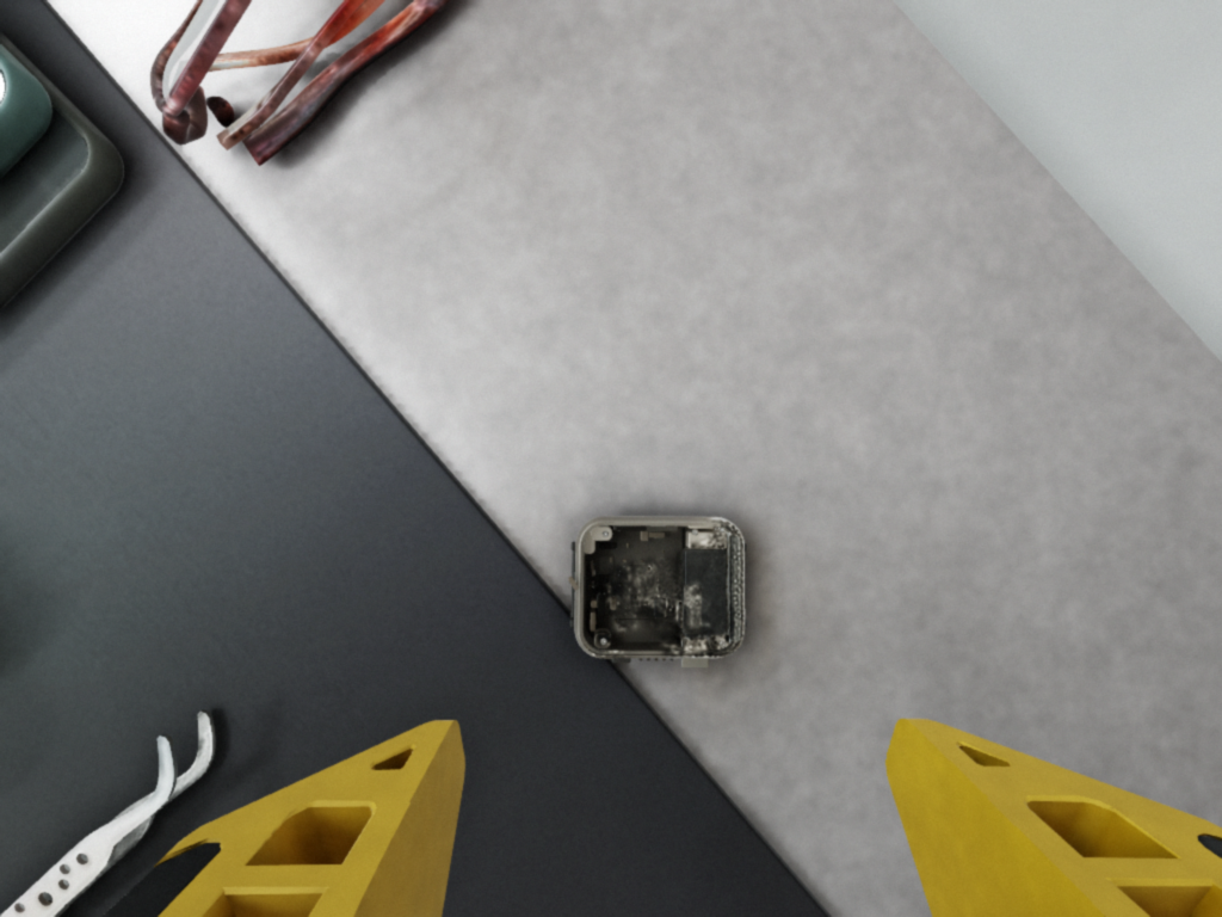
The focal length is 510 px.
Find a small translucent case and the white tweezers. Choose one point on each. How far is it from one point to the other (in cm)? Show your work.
Small translucent case: pixel (615, 580), depth ≈ 13.6 cm
White tweezers: pixel (110, 835), depth ≈ 12.7 cm
Difference across the image ≈ 14.0 cm
Depth difference = 13.6 − 12.7 = 0.9 cm
Total distance = √(difference across the image² + depth difference²) = √(14.0² + 0.9²) = 14.0 cm
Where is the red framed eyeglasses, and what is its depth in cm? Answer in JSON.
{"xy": [180, 53], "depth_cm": 12.5}
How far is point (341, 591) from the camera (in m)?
0.139
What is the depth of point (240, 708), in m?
0.139
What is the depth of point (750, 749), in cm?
14.1
